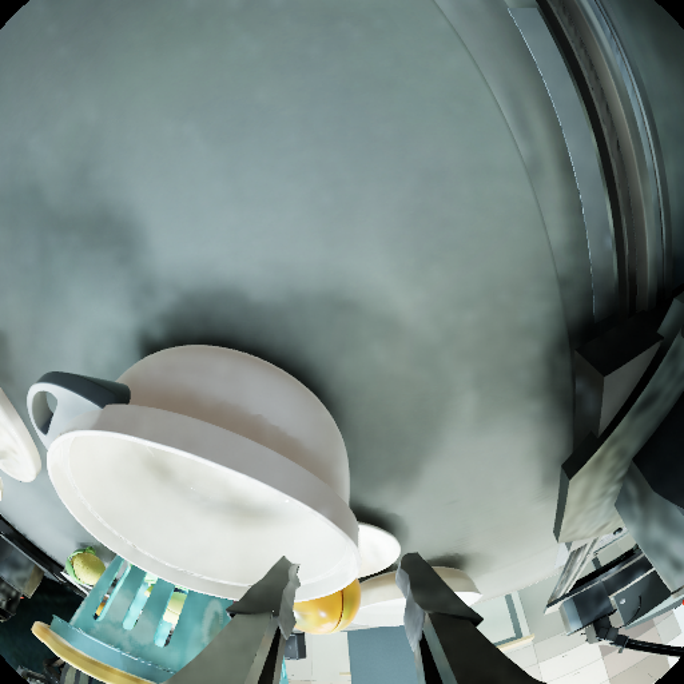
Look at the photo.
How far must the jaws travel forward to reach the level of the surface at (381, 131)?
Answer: 1.2 centimeters
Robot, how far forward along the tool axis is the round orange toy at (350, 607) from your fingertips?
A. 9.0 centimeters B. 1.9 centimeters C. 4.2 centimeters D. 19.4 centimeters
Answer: C
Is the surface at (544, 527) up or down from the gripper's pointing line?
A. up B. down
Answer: B
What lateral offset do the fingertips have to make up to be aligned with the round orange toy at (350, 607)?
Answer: 0.3 centimeters right
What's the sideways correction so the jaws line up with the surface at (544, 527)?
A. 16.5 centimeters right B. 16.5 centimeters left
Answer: A
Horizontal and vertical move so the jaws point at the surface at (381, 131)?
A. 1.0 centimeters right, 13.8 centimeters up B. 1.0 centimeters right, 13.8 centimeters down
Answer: A
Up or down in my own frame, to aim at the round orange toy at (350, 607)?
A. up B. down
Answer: B
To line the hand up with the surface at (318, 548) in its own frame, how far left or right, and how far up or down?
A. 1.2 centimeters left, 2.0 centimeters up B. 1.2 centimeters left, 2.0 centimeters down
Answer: B
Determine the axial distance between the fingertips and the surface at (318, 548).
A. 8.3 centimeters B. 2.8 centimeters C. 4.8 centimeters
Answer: B
